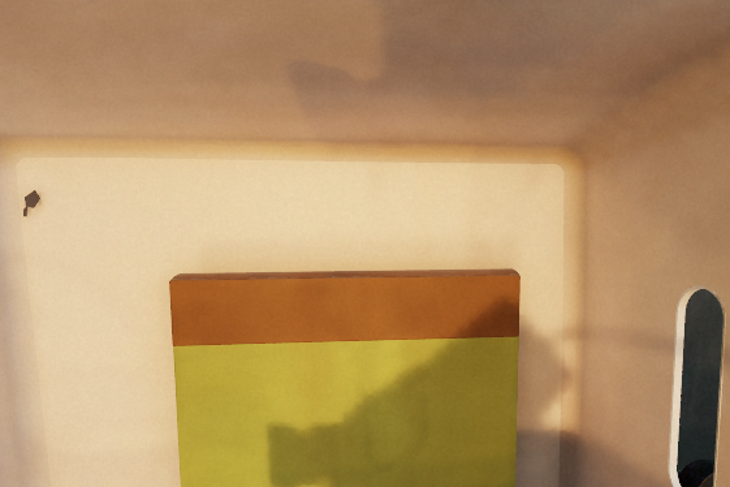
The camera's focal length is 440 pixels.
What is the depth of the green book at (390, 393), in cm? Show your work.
Actual span ≈ 19.6 cm
Opposite edges: (175, 402), (517, 389)
Apparent span = √((517 − 175)² + (402 − 389)²) = 342 px
Depth = focal length × actual span / apparent span = 440 × 19.6 / 342 = 25.2 cm
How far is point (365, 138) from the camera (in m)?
0.26
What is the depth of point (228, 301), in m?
0.24
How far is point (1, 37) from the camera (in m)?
0.15
